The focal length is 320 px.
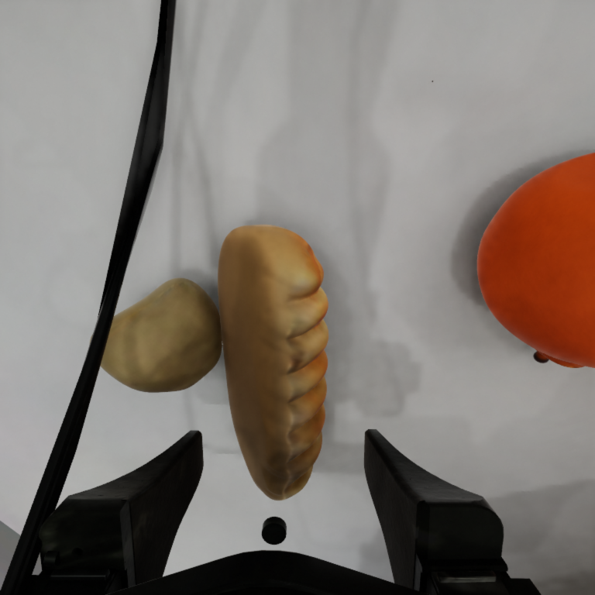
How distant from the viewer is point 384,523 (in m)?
0.129

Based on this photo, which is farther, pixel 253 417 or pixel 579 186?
pixel 253 417

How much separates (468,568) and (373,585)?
37 millimetres

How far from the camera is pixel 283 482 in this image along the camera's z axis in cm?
15.9

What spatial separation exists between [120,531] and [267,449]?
0.070 meters

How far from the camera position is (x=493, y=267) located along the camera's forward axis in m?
0.123

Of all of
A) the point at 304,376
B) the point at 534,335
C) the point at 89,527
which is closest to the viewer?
the point at 89,527

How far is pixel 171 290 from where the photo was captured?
0.152 metres

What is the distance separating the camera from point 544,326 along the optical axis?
0.107 m

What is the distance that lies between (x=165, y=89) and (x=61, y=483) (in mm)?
143

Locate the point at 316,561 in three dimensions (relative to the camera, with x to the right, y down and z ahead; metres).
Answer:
(0.004, 0.062, 0.075)

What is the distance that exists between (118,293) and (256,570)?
0.100 meters

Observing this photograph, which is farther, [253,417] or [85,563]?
[253,417]

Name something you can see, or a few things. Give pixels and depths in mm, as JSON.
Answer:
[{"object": "brown potato", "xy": [167, 325], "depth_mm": 144}, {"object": "ridged bread", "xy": [251, 276], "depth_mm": 127}]

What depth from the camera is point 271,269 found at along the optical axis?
12.2cm

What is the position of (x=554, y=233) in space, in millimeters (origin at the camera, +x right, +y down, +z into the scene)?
(82, -20, 102)

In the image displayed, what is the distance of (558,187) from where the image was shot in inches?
4.35

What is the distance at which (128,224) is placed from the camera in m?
0.131
